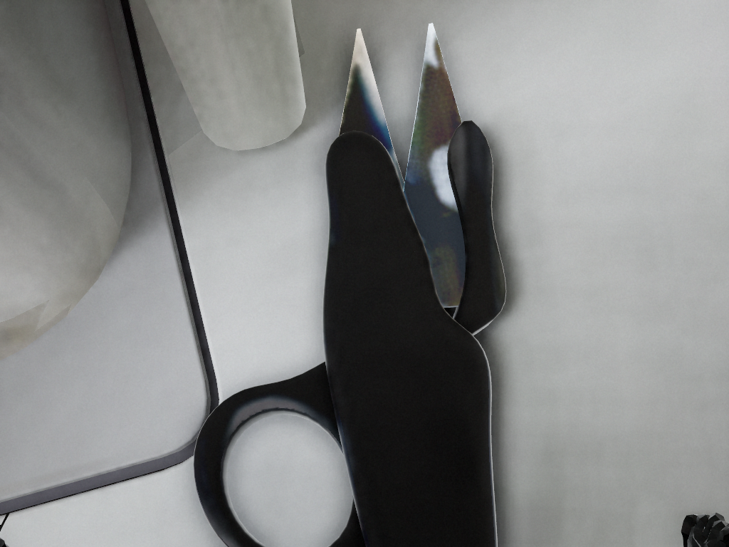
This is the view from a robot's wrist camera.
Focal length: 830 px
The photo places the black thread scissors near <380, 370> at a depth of 13.7 centimetres.
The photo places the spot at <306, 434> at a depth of 14.6 centimetres.
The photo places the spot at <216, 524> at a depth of 13.3 centimetres.
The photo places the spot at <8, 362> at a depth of 14.9 centimetres.
